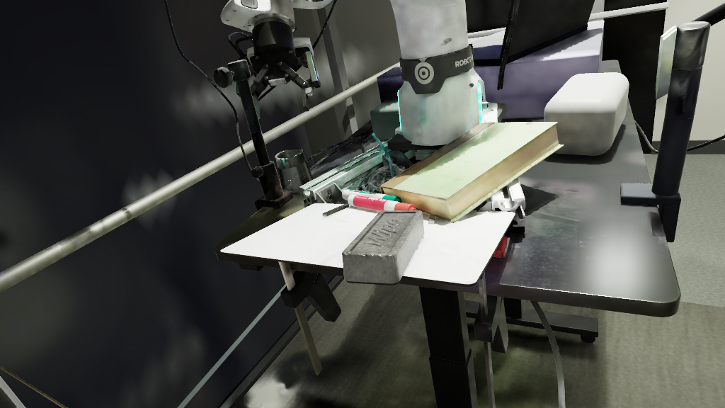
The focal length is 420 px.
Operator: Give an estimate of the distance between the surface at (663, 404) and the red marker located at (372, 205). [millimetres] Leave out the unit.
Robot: 1281
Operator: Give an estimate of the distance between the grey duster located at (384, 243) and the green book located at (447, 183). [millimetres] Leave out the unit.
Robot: 175
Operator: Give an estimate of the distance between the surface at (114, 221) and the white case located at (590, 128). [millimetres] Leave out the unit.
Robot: 1035
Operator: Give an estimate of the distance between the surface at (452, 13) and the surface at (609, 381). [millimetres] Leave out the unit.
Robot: 1318
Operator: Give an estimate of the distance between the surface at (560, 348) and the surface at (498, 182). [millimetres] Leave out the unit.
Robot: 1255
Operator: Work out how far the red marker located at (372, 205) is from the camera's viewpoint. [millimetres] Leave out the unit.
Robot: 572
